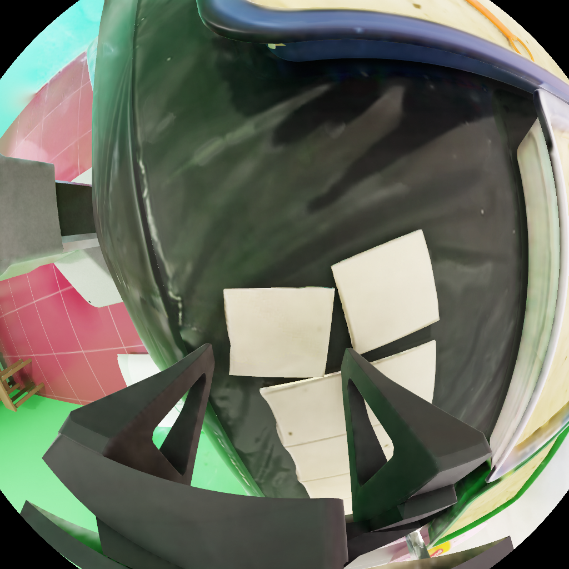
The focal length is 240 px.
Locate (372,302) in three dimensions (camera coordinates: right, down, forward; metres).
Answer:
(0.043, 0.009, 0.113)

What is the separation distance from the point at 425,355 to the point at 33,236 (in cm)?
47.2

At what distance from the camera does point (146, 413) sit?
53 millimetres

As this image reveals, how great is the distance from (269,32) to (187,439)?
0.150 metres

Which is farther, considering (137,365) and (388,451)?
(137,365)

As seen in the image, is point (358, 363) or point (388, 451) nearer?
point (358, 363)

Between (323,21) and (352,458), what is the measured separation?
159 millimetres

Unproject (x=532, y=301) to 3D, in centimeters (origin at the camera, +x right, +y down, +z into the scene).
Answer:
(17.0, 1.2, 10.3)

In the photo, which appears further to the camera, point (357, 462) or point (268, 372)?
point (268, 372)

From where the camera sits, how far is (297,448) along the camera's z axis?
0.452ft

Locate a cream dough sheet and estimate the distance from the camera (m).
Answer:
(375, 318), 0.115 m

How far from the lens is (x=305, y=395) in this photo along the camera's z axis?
0.126 meters

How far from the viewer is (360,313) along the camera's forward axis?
11.4 centimetres

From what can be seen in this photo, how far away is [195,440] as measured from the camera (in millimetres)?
85

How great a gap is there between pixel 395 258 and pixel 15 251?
1.394ft

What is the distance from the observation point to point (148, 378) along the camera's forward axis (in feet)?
0.224

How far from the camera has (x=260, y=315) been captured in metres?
0.115

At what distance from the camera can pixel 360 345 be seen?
119 millimetres
